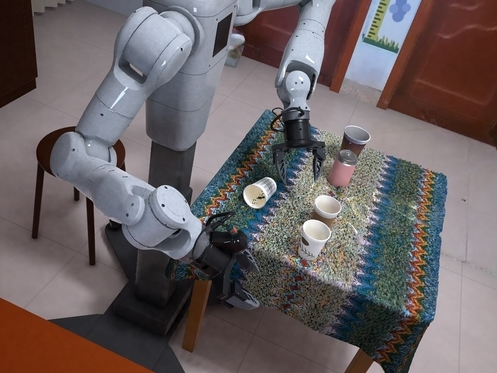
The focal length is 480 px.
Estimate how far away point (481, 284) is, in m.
2.332
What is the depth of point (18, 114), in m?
2.623
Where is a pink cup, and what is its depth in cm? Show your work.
Location: (341, 165)
Edge pixels: (335, 186), (350, 150)
Size in pixels = sqrt((350 - 335)**2 + (186 - 150)**2) = 39 px
True size ~ 12.2 cm
Depth = focal length * true size / size in pixels = 480 * 12.2 / 39 = 150.2 cm
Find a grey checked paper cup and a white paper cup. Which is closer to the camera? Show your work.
Grey checked paper cup: pixel (255, 190), depth ~ 141.5 cm
White paper cup: pixel (315, 243), depth ~ 121.1 cm
Comparison: 121.1 < 141.5
Answer: white paper cup
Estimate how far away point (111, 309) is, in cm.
176.6
